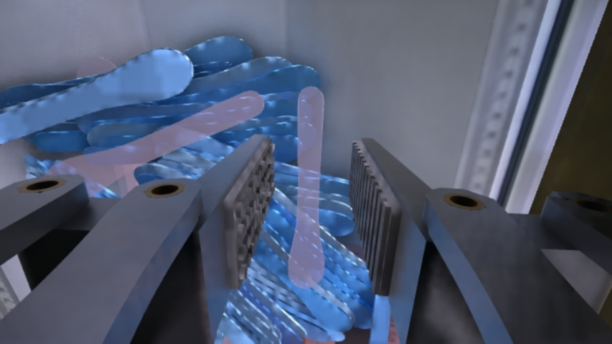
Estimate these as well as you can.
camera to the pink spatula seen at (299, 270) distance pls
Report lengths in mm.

Approx. 175 millimetres.

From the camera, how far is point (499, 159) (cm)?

Approx. 15.5 centimetres.

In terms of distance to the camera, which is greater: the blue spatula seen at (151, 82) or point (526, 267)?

The blue spatula seen at (151, 82).

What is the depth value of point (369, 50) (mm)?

Approx. 154 millimetres.

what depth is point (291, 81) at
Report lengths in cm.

Approx. 16.0 centimetres.

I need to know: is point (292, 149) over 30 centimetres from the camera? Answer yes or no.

No.

